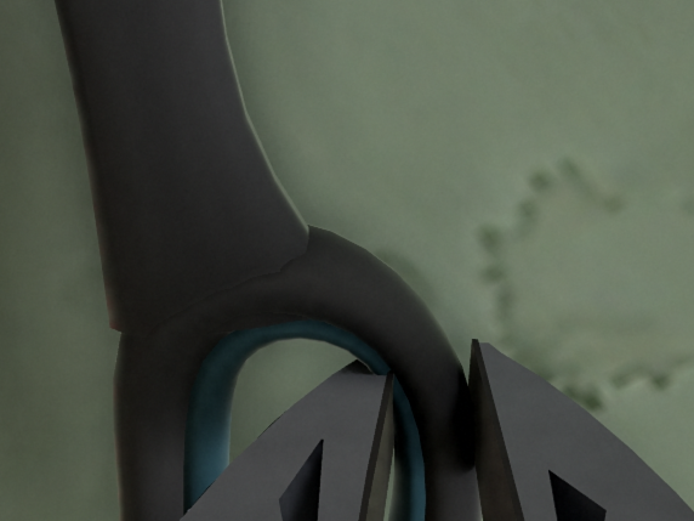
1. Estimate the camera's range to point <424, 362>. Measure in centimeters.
about 10.3 cm
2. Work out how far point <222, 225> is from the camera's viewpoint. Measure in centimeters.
about 9.5 cm
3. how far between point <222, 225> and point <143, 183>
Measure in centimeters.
about 0.8 cm
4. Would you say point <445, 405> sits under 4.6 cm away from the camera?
no
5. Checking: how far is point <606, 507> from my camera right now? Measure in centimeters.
about 8.9 cm
